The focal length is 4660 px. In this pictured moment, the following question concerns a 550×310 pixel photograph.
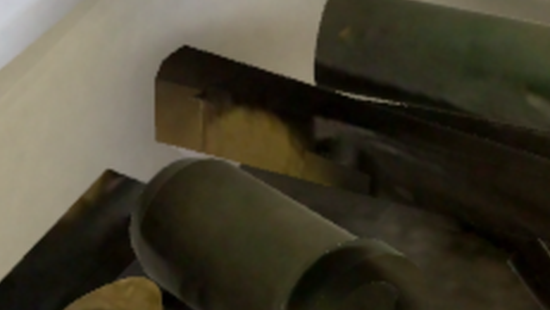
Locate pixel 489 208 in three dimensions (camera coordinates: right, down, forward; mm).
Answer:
(71, 18, 1533)

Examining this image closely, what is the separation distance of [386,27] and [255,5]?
4.5 centimetres

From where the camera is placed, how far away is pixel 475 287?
152.8 centimetres

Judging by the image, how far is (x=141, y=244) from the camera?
1507mm

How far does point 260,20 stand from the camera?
5.210ft

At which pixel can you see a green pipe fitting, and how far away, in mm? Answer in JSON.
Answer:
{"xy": [279, 258], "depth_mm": 1466}

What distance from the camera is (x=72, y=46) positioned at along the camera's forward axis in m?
1.525

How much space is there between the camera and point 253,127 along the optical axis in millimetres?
1561

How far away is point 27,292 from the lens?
4.953ft

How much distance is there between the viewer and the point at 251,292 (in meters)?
1.468

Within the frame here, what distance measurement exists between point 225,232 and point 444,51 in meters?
0.131

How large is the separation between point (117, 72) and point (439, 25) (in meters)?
0.112

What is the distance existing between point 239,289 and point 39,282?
0.077 metres

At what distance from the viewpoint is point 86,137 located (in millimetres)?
1547

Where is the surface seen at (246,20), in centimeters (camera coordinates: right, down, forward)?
(-1.0, -4.6, 158.5)
